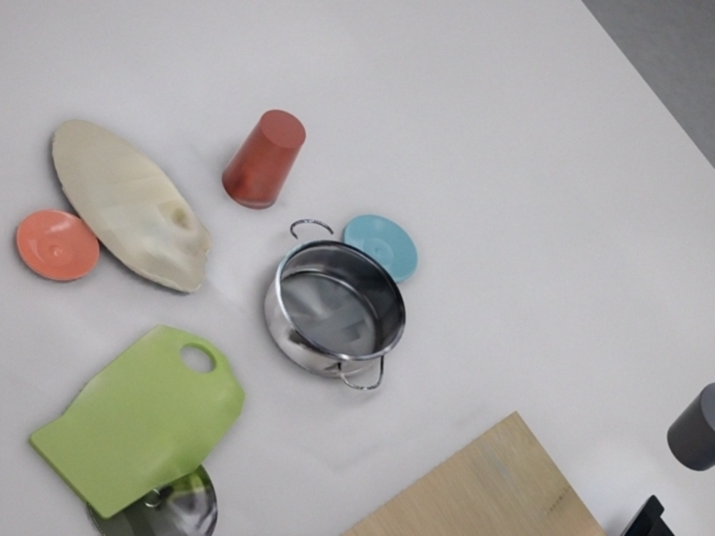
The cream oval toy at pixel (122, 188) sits 0.957 metres from the camera.
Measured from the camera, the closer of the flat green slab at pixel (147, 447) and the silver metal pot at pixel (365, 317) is the flat green slab.
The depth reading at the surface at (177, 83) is 1.053 metres.
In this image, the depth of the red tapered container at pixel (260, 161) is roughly 0.980 metres.
